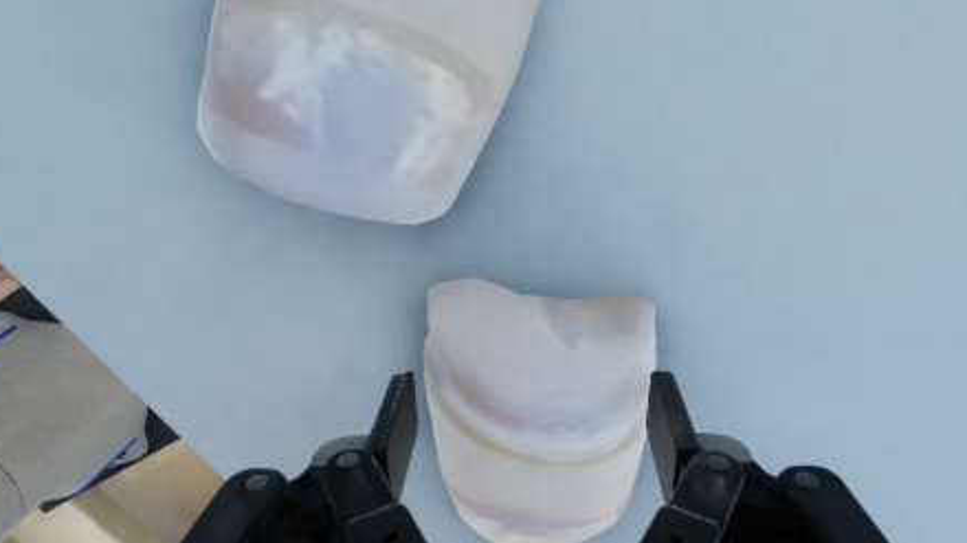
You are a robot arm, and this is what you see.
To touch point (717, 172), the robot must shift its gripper 5 centimetres to the right, 6 centimetres up and 2 centimetres forward.
